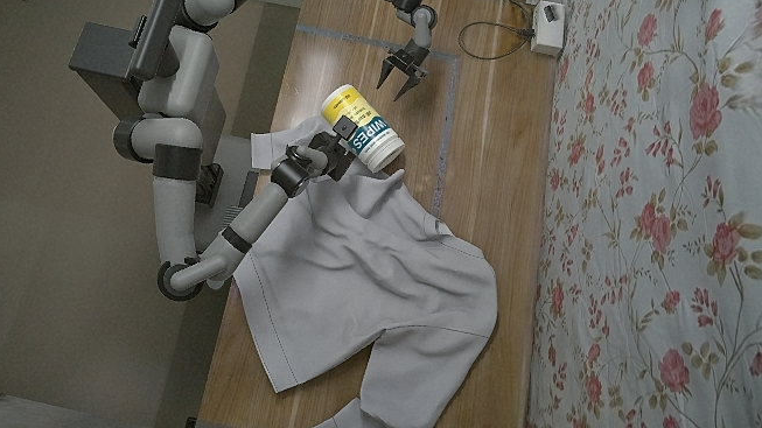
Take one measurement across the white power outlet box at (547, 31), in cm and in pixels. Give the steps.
Physical span ≈ 14.7 cm
Edges: (546, 54), (550, 2)
Span in the image = sqrt((550 - 546)^2 + (54 - 2)^2) = 52 px
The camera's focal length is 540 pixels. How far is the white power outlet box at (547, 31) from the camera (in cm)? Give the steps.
Depth = focal length * physical span / span in the image = 540 * 14.7 / 52 = 152.7 cm
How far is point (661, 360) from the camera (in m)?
0.839
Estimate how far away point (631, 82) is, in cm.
104.1
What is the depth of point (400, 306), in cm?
129.5
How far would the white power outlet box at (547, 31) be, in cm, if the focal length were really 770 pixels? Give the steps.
Depth = focal length * physical span / span in the image = 770 * 14.7 / 52 = 217.7 cm
